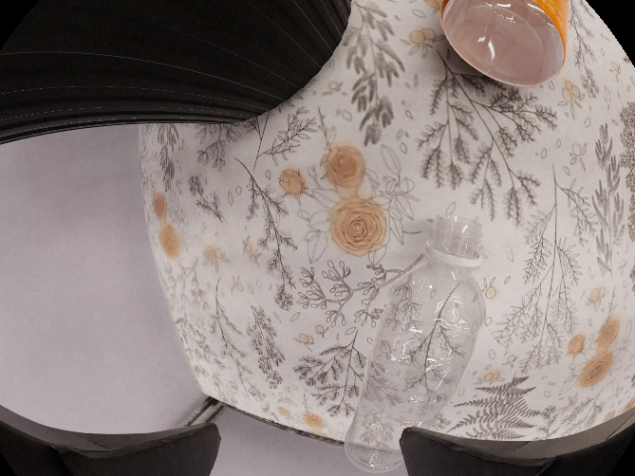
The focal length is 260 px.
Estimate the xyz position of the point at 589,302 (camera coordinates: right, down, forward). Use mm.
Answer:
(206, 44, 109)

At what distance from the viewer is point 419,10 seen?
0.114 metres

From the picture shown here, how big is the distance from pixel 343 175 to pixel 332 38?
9.4 centimetres

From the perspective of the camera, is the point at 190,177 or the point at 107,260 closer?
the point at 190,177

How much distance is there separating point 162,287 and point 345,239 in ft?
0.885

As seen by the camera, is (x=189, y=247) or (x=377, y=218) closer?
(x=377, y=218)

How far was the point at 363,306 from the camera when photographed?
18.0 centimetres

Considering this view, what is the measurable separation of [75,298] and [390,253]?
0.330 meters

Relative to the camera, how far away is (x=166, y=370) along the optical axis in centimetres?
30.2

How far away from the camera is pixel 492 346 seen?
14.8 centimetres

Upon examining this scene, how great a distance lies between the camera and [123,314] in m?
0.253

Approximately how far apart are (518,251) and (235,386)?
322mm

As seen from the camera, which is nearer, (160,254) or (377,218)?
(377,218)

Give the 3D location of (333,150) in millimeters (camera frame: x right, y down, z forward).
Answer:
(11, -58, 162)

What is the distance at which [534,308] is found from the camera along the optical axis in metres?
0.131

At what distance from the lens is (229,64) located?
0.308 ft

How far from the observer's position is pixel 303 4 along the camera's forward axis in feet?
0.283
